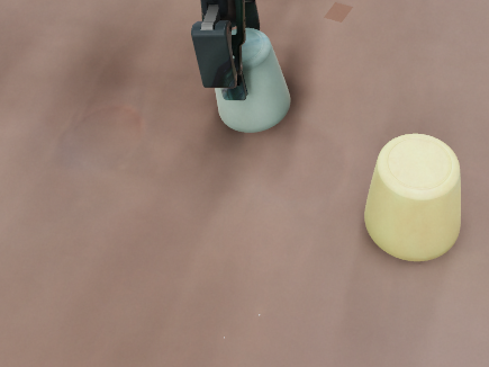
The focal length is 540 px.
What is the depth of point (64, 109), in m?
0.609
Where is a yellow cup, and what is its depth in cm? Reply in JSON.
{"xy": [405, 194], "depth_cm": 37.5}
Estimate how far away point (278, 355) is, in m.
0.400
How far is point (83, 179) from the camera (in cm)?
53.9
